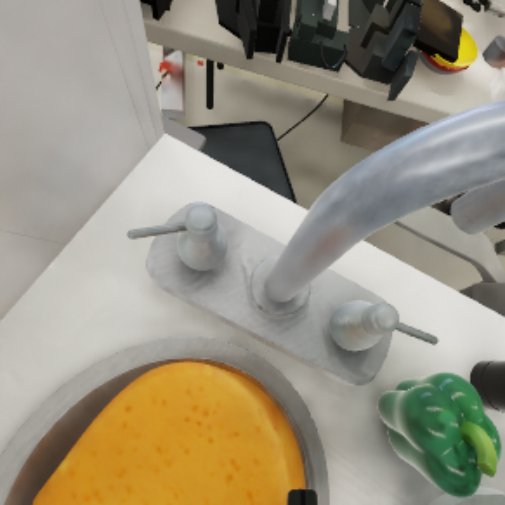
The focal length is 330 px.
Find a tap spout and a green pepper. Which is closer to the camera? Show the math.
Tap spout: at (495, 158), depth ≈ 7.5 cm
Green pepper: at (438, 406), depth ≈ 15.4 cm
Depths: 7.5 < 15.4
Answer: tap spout
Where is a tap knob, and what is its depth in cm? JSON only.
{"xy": [346, 325], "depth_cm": 17.5}
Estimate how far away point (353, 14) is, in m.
0.75
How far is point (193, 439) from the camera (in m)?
0.16
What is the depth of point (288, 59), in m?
0.66
